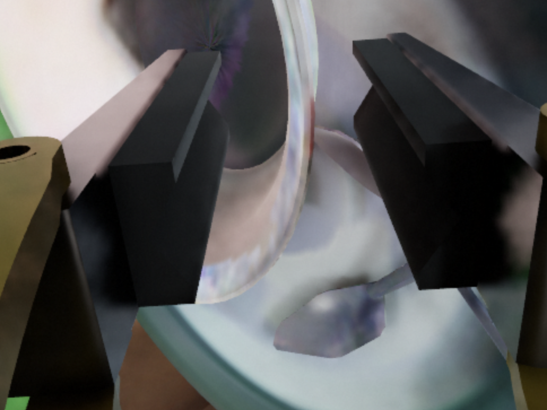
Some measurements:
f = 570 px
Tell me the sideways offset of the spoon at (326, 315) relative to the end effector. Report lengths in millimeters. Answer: right: 16
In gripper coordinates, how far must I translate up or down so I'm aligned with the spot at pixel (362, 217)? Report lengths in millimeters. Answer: down: 53
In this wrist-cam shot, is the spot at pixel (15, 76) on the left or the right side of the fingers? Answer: left
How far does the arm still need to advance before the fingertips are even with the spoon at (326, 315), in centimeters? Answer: 4.8
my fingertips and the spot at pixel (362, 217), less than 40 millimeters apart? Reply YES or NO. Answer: NO.
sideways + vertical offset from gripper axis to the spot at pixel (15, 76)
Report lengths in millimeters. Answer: left: 97 and down: 15
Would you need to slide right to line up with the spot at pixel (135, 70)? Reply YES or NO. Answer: NO.
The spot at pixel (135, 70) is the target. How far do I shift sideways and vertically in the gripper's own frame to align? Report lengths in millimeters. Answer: left: 57 and down: 16
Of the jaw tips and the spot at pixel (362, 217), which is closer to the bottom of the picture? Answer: The spot at pixel (362, 217).
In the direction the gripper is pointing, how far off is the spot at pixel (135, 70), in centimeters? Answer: 9.2
